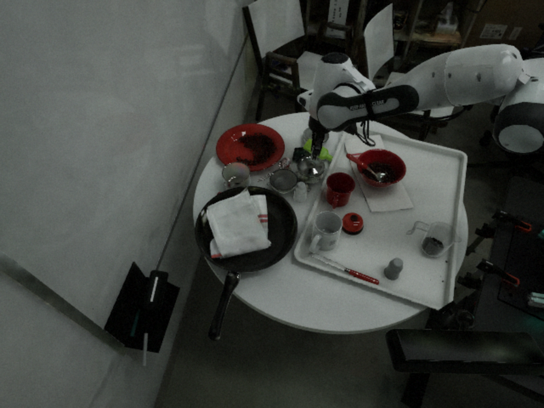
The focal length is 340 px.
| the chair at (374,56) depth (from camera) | 6.5 feet |
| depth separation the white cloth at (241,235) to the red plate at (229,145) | 1.0 feet |
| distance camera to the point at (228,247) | 3.3 feet |
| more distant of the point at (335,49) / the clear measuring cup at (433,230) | the point at (335,49) |
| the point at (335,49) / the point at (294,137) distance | 5.7 feet |
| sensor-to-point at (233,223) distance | 3.3 feet |
